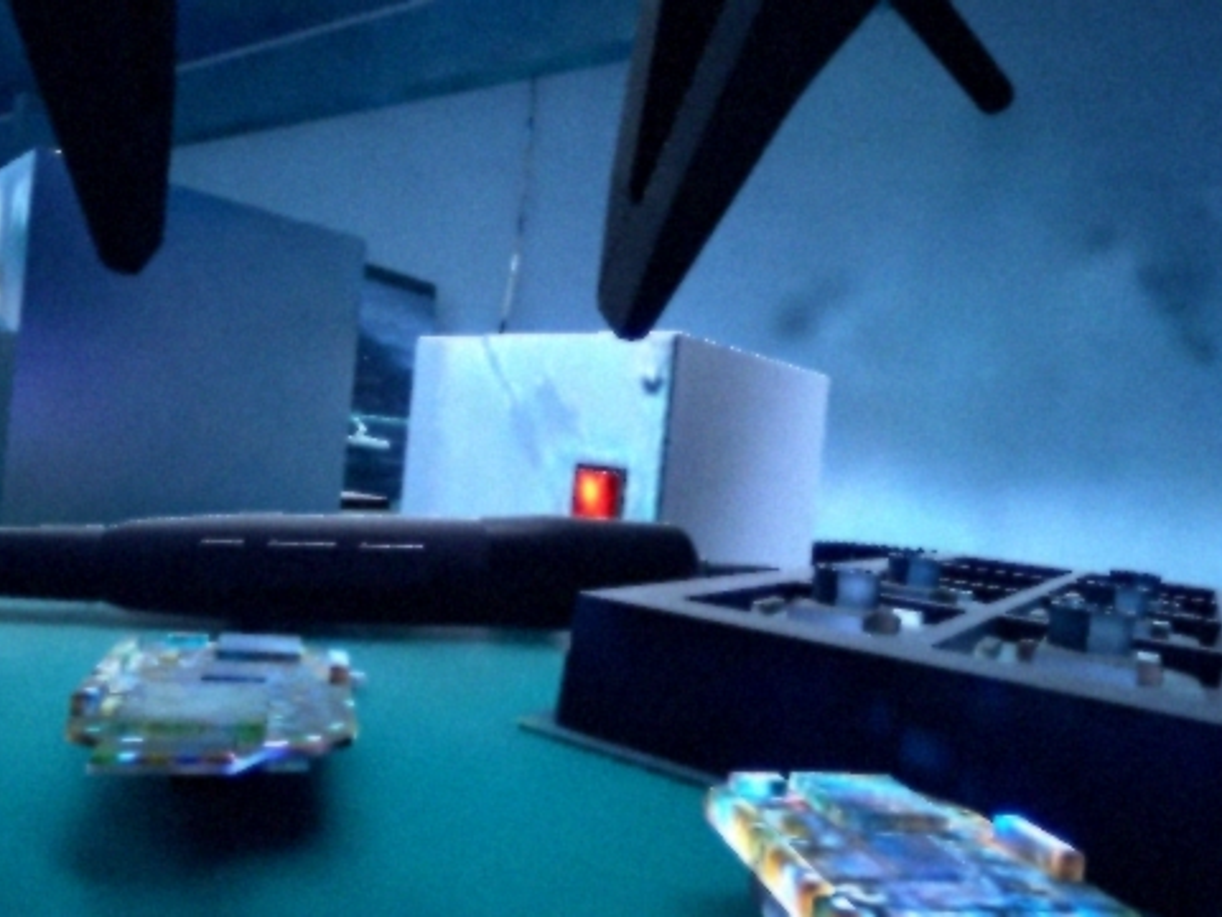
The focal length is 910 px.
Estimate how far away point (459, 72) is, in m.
0.865
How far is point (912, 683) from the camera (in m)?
0.149
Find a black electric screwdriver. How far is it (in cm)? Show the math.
Pixel: (138, 556)
Endpoints: (257, 514), (257, 620)
Size in the image = 620 - 514 = 106 px
True size: about 3.0 cm
Distance = focal length * true size / size in the image = 910 * 3.0 / 106 = 25.8 cm
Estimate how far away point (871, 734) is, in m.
0.151
